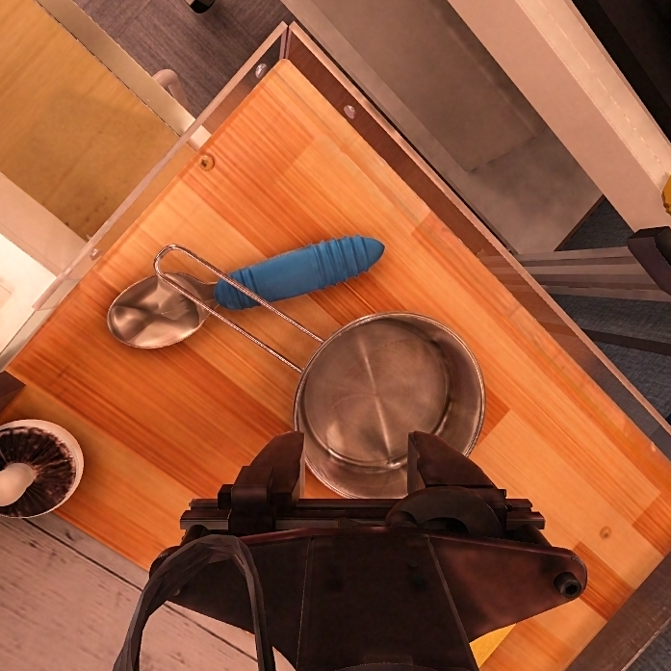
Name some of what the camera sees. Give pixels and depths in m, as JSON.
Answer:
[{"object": "silver metal vessel", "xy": [436, 389], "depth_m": 0.239}, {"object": "spoon", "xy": [328, 267], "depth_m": 0.203}]

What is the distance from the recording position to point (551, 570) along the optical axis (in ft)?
0.31

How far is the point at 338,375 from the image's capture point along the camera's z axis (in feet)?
0.74

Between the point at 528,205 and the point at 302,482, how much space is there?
0.59 m

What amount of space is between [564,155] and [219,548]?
698mm

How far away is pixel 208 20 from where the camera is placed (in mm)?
655

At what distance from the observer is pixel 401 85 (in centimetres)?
51.0

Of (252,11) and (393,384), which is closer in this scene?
(393,384)

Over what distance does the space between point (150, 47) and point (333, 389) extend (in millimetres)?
703

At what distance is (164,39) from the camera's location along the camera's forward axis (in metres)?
0.65

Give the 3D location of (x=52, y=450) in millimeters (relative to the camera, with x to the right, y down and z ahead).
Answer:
(-129, 52, 186)

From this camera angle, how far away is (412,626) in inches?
2.73

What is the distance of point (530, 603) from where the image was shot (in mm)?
96

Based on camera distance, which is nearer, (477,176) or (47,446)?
(47,446)

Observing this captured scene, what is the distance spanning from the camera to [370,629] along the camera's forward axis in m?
0.07

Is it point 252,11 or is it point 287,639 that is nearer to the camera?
point 287,639

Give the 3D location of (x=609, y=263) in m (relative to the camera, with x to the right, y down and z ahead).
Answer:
(0.299, -0.078, 0.447)

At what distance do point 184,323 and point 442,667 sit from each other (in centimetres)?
17.8
